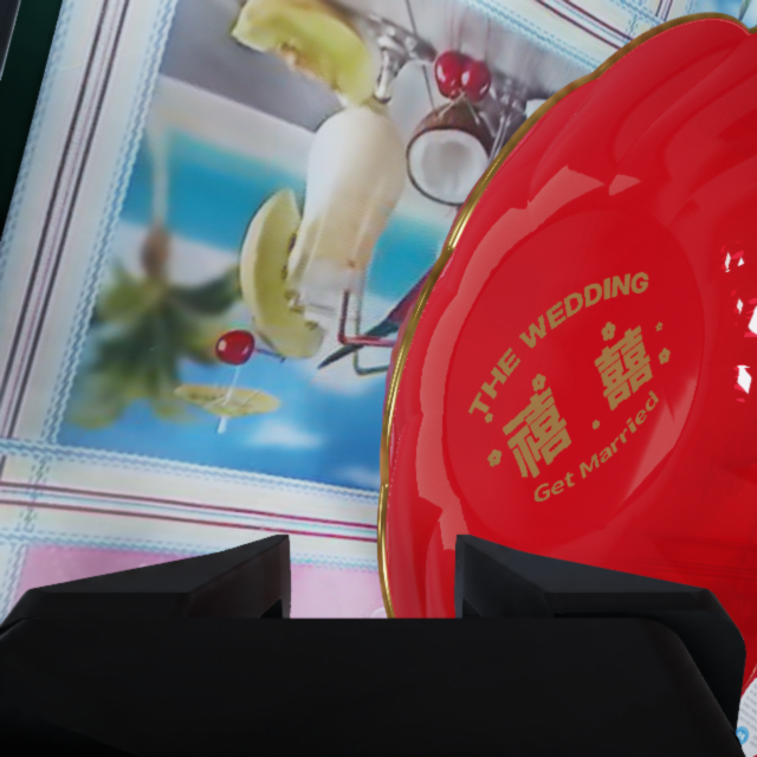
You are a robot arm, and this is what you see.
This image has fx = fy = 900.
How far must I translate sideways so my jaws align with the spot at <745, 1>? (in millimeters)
114 mm right.
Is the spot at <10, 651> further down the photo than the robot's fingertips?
Yes.
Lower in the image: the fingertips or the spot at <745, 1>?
The fingertips.
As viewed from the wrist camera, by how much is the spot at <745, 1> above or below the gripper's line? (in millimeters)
116 mm up.
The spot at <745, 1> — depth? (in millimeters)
275 mm.
